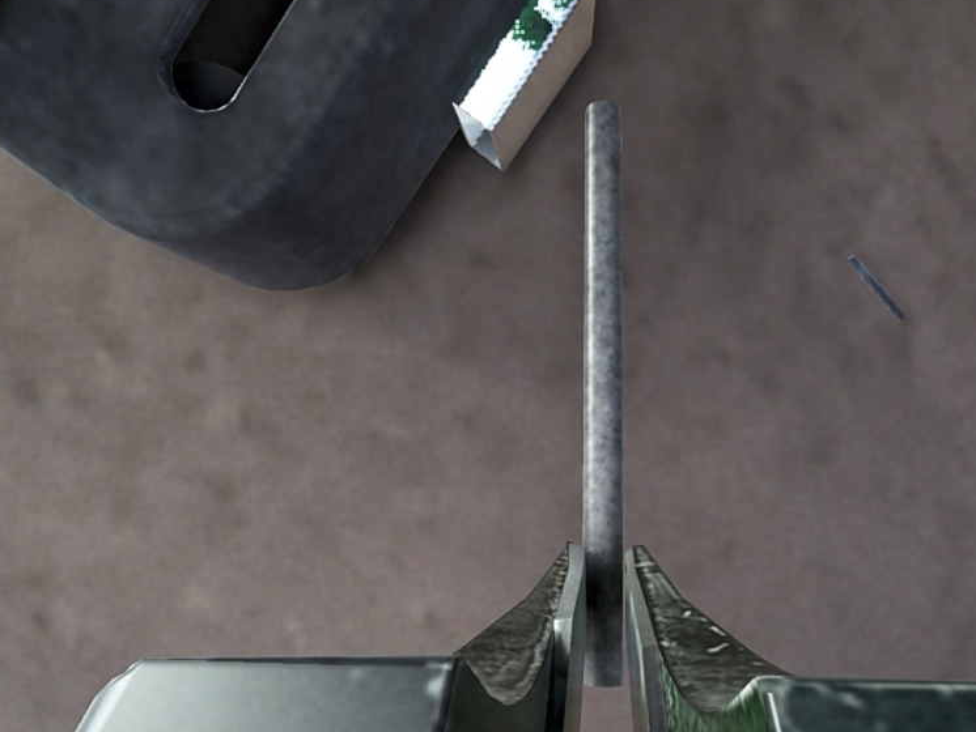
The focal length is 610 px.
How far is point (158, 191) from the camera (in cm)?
13.9
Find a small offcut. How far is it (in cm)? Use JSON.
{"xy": [550, 37], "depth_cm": 16.7}
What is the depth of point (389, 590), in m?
0.228
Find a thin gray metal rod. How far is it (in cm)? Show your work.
Position in the image: (597, 290)
Edge pixels: (603, 100), (603, 687)
Span in the image = 687 − 100 = 587 px
Physical span ≈ 15.1 cm
Depth = focal length × physical span ÷ span in the image = 610 × 15.1 ÷ 587 = 15.7 cm
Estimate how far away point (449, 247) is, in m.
0.211
